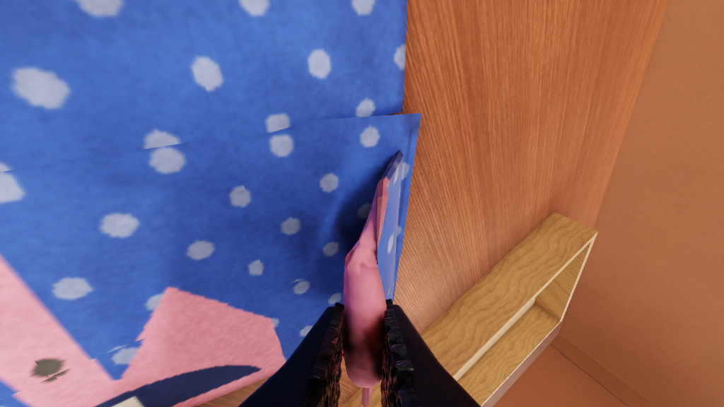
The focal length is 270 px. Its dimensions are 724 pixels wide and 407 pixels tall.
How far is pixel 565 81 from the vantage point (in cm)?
19.7

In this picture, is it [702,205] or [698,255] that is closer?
[702,205]

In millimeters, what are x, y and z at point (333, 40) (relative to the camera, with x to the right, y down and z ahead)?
(-10, -55, 93)

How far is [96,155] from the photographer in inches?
2.97

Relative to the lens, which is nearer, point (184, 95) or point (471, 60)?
point (184, 95)

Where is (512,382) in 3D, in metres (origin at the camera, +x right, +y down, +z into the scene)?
(0.411, 0.488, 0.745)

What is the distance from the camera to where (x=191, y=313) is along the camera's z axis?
0.113 m

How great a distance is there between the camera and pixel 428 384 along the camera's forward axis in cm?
5.1

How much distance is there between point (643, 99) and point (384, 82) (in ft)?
1.097

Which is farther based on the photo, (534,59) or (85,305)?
(534,59)

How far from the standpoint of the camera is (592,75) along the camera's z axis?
0.214 metres

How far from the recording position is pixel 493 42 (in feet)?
0.465

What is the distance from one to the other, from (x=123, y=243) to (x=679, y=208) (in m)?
0.508

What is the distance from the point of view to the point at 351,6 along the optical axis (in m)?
0.091

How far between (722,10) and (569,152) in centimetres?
13.6

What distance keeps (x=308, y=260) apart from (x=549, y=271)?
24.6cm

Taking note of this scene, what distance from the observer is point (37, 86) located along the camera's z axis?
0.064 meters

